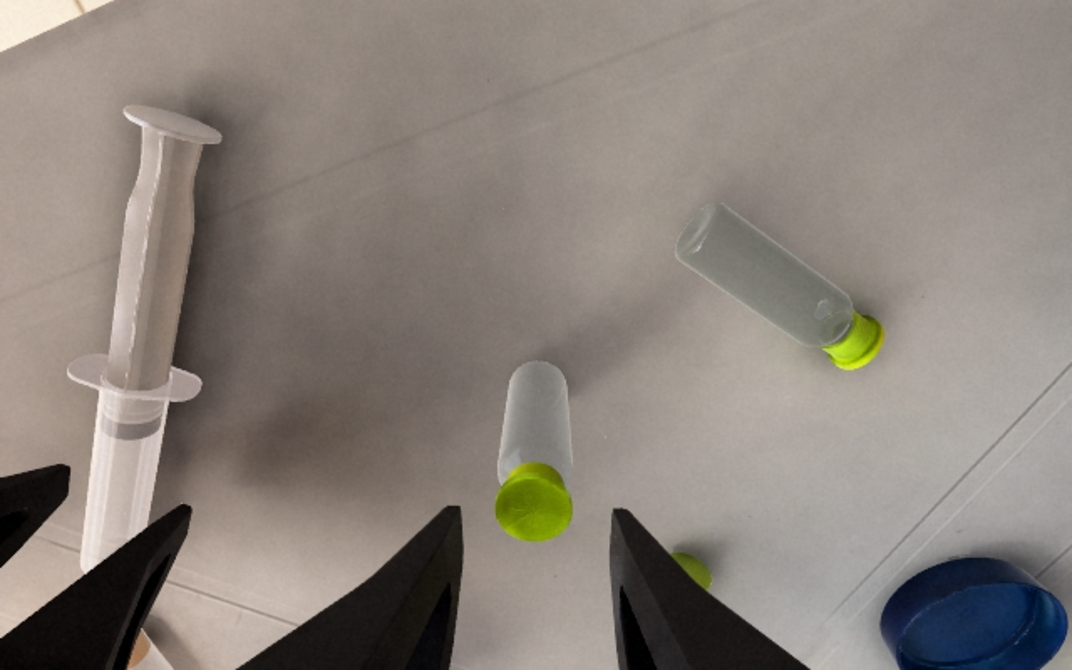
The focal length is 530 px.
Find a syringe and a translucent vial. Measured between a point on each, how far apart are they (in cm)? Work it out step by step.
Syringe: at (138, 431), depth ≈ 16.5 cm
Translucent vial: at (843, 332), depth ≈ 15.0 cm
Offset in the image plane ≈ 21.3 cm
Depth offset = 16.5 - 15.0 = 1.5 cm
Total distance = √(offset in the image plane² + depth offset²) = √(21.3² + 1.5²) = 21.4 cm
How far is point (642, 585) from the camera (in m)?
0.079
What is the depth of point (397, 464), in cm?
18.9
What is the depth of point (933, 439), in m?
0.182
